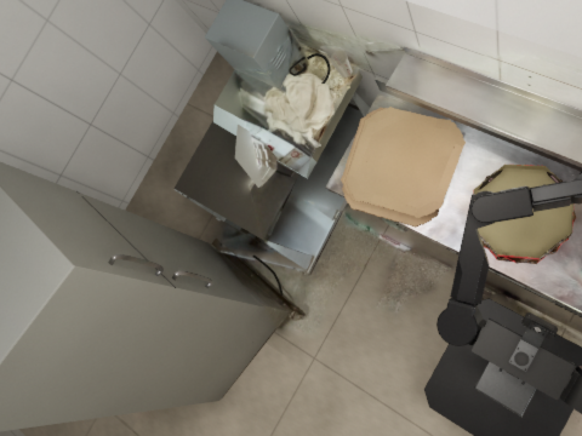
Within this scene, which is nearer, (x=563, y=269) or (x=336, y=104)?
(x=563, y=269)

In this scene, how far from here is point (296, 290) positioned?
3.404 metres

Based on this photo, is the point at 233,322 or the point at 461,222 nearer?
the point at 461,222

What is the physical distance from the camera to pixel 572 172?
2.178 meters

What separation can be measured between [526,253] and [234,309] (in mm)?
1366

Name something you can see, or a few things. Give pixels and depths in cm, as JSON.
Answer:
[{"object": "grey machine", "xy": [256, 34], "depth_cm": 270.2}, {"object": "beige cloth", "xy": [307, 116], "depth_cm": 285.9}, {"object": "flat cardboard sheet", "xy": [386, 173], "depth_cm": 239.5}]

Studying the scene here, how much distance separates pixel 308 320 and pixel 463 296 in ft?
5.632

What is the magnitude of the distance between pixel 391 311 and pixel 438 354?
33.8cm

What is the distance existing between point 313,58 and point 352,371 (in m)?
1.712

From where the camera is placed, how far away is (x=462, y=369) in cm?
274.4

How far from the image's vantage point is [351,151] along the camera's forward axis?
2488 mm

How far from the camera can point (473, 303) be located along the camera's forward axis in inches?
66.97

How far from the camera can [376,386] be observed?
311.2 cm

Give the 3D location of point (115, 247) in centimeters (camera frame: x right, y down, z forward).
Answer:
(-66.1, 11.2, 217.0)

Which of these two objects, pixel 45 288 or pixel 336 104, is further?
pixel 336 104

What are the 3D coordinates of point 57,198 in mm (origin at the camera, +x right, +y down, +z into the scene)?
(-903, -78, 2231)

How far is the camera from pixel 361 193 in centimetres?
241.4

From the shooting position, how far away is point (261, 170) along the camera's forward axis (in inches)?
113.87
